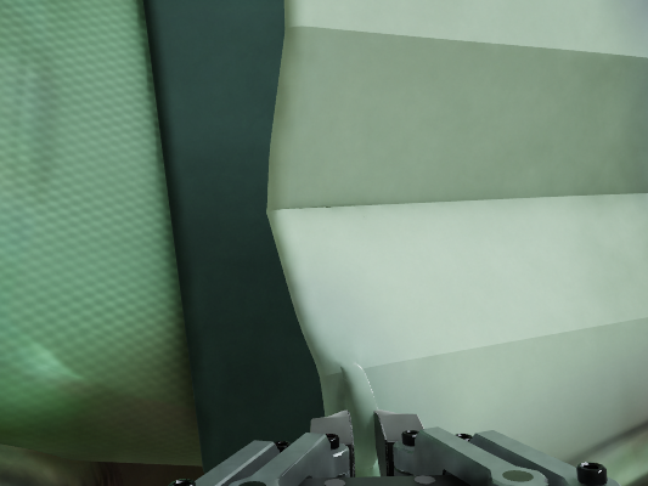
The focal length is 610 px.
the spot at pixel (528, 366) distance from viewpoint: 11.4 in
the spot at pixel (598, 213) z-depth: 14.7 in
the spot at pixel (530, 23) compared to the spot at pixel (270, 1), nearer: the spot at pixel (530, 23)
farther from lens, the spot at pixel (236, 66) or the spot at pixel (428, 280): the spot at pixel (236, 66)
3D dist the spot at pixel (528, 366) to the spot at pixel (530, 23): 7.0 in
